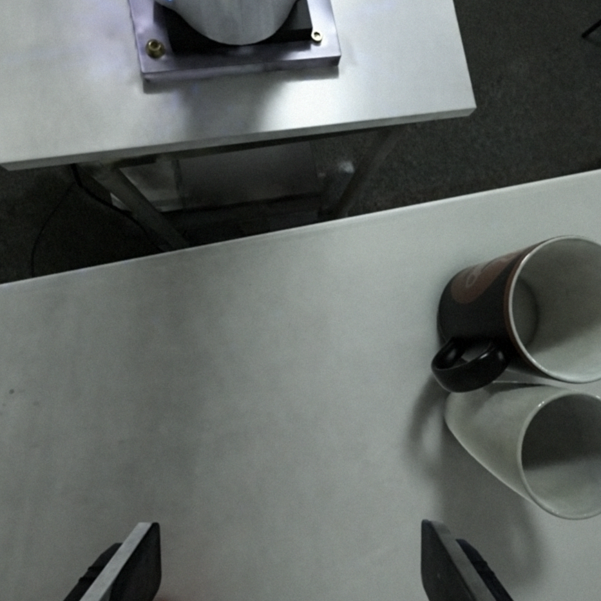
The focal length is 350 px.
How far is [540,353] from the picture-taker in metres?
0.265

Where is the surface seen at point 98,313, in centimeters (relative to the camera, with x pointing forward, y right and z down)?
(26.8, -15.3, 1.1)

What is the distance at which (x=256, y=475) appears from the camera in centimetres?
26.9

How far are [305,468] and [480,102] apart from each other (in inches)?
59.72

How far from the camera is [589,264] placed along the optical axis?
230 mm

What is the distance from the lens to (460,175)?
128.1cm

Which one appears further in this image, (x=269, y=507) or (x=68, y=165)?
(x=68, y=165)

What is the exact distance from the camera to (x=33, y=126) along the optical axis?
41.7 cm

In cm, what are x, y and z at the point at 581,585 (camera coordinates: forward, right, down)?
(28.6, 24.1, 24.5)

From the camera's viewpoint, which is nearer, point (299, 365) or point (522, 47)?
point (299, 365)

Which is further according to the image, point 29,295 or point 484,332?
point 29,295

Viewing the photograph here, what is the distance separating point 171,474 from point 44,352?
0.131 m

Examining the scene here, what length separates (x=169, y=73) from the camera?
42.6 centimetres

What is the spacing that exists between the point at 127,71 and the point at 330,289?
15.23 inches

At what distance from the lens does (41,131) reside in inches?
16.43

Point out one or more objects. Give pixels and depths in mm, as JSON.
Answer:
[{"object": "black mug", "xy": [578, 319], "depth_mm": 251}, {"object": "white mug", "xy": [582, 469], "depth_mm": 212}]

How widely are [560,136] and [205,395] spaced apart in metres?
1.670

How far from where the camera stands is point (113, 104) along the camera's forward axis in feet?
1.410
